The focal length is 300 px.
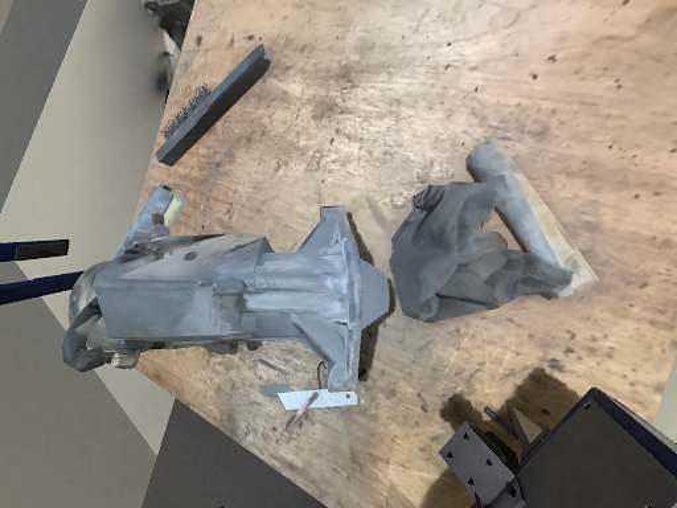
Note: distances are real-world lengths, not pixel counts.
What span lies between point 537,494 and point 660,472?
6.2cm

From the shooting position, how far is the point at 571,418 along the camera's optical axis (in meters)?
0.160

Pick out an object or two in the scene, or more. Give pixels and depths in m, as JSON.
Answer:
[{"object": "grey rag cloth", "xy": [475, 279], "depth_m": 0.267}, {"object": "white flat blade", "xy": [299, 401], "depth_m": 0.346}, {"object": "wire brush", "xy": [201, 121], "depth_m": 0.423}, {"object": "grey housing", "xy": [183, 274], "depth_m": 0.219}]

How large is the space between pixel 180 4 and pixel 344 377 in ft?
3.877

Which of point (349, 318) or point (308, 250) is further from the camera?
point (308, 250)

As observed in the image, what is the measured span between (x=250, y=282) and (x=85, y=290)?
189 mm

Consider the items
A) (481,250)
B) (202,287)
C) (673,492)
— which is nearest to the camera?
(673,492)

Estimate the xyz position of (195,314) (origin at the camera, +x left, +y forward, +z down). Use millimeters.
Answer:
(107, 226, 45)

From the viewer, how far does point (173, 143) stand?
437mm

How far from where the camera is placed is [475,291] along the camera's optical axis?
0.884 feet

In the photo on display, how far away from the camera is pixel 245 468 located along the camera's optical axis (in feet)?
1.636

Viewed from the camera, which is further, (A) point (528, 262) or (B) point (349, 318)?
(A) point (528, 262)

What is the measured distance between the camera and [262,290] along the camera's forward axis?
0.795 ft

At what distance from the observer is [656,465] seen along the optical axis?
10.2cm

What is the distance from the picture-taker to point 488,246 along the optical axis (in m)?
0.271

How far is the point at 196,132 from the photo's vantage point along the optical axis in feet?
1.429

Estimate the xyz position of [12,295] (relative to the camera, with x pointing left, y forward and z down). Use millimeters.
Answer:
(372, 345, 48)
